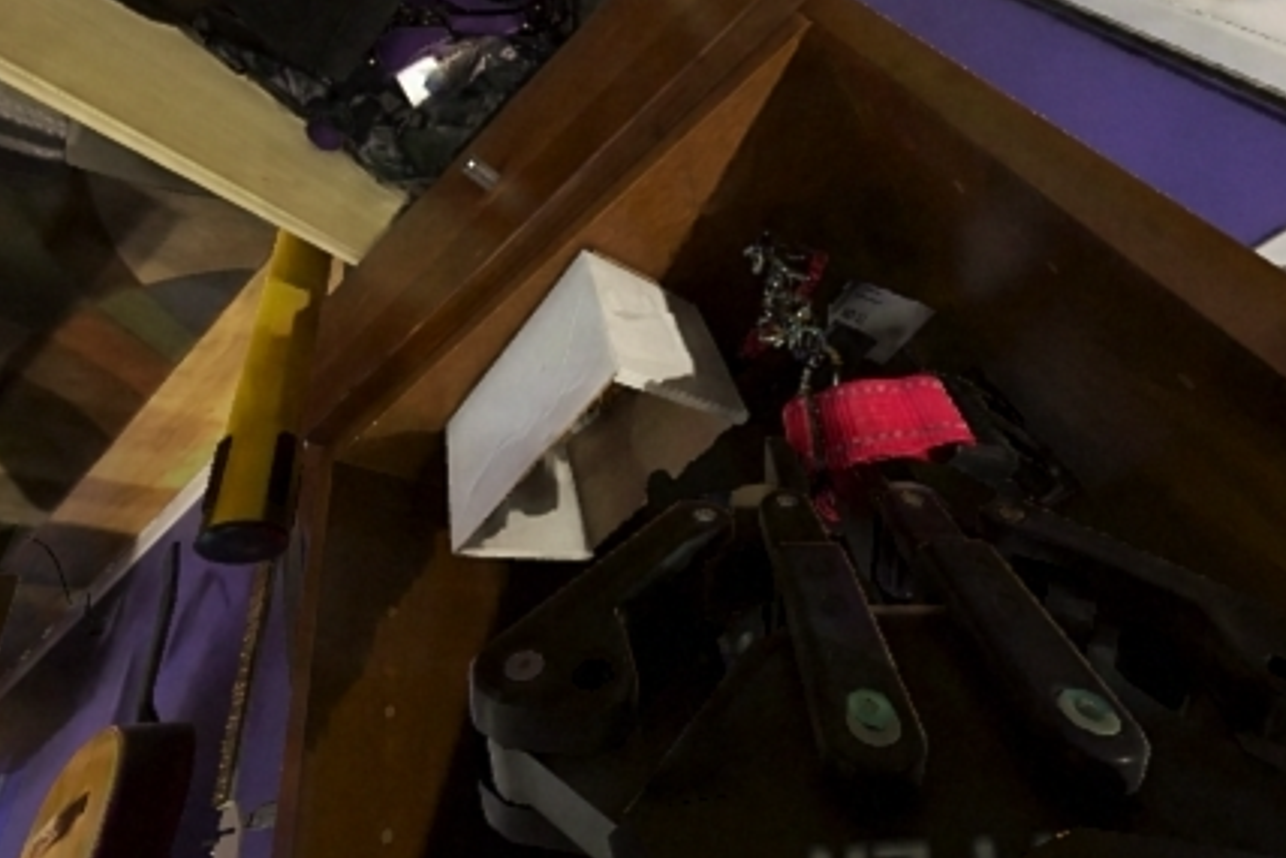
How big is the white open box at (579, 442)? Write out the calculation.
Actual size ≈ 17.1 cm
Edges: (491, 556), (690, 301)
Size in the image = √((690 - 491)² + (556 - 301)²) = 323 px
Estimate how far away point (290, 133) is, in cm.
42.2
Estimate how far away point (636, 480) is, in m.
0.320
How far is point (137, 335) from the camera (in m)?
1.349
